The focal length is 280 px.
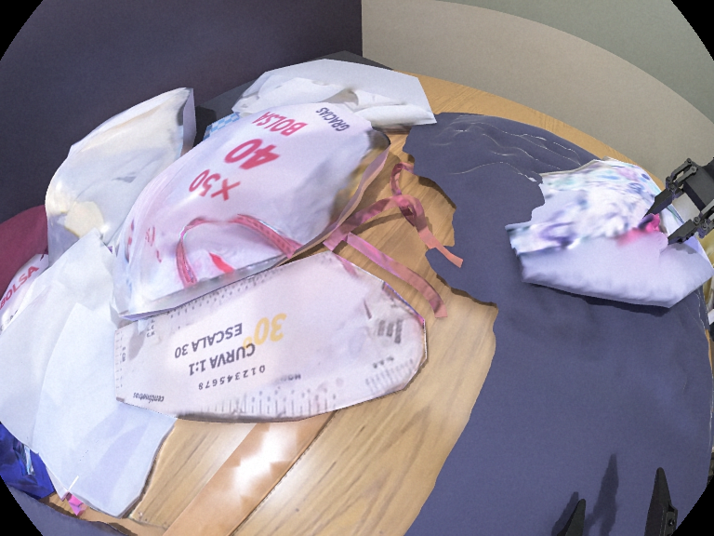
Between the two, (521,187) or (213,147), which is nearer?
(521,187)

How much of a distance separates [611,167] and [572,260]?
26.6 cm

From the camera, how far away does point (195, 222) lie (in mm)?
290

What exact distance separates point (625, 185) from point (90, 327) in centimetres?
77.8

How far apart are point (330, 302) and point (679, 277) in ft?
1.35

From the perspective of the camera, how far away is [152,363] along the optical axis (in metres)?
0.25

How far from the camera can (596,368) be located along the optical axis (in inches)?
8.70

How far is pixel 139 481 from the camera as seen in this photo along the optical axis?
0.554 ft

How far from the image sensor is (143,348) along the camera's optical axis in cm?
25.7

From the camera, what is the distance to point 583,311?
245mm

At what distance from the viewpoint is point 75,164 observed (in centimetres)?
25.9

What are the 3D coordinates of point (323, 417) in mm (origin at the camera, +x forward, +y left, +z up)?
(227, 29, -132)

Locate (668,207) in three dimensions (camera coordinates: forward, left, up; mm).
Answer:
(241, -484, 93)

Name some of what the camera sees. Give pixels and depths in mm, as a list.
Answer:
- long wooden ruler [243, 475]: 191 mm
- white pattern paper [114, 448]: 181 mm
- folded white printed cloth [616, 242]: 225 mm
- pink strap [346, 227]: 347 mm
- white plastic bag [273, 169]: 326 mm

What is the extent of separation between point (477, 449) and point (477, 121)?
1.733 feet

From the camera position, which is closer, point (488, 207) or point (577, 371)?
point (577, 371)

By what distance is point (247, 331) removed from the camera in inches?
10.78
